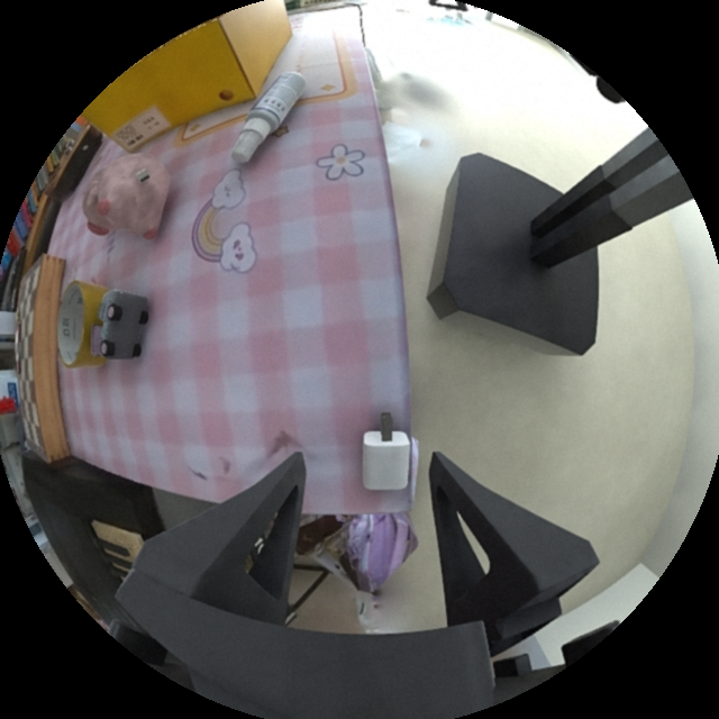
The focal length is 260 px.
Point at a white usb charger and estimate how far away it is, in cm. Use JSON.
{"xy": [385, 472], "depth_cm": 13.1}
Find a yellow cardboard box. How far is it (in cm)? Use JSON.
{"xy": [253, 90], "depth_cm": 14.2}
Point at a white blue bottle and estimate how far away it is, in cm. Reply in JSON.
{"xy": [270, 116], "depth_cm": 13.1}
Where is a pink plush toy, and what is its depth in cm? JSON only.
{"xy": [140, 190], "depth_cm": 11.3}
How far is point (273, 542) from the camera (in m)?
0.076
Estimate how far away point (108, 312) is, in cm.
12.5
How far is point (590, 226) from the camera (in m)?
0.348
